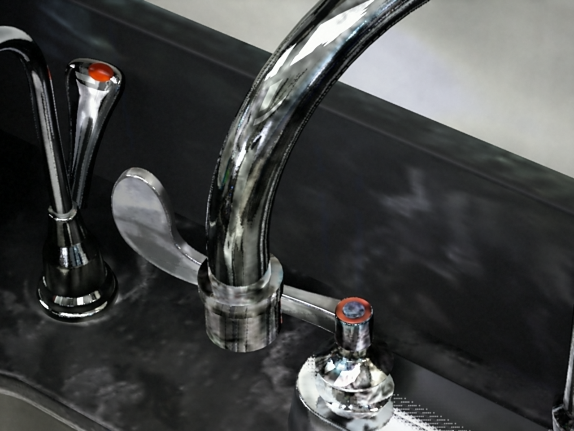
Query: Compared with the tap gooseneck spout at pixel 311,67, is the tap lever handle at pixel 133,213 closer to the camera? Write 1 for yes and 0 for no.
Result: 0
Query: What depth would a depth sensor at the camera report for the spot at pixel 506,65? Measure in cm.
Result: 65.2cm
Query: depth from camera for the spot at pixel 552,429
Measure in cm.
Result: 64.1cm
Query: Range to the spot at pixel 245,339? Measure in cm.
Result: 47.5cm
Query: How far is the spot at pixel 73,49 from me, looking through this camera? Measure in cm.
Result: 78.1cm
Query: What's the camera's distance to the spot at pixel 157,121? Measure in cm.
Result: 77.6cm
